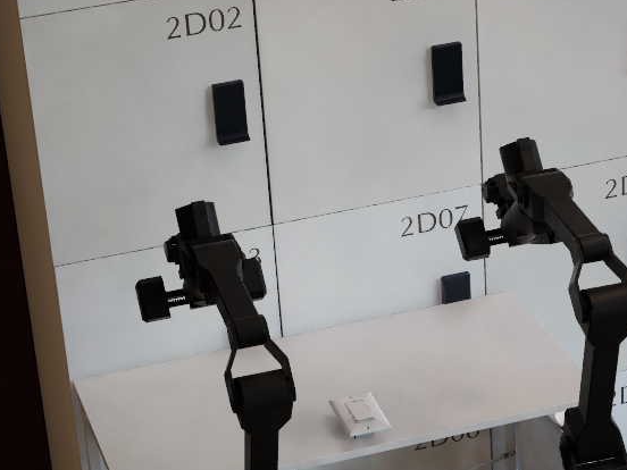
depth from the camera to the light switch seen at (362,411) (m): 3.3
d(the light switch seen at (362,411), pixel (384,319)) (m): 0.4
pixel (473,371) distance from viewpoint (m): 3.4
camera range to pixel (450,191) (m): 3.6
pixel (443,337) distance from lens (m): 3.5
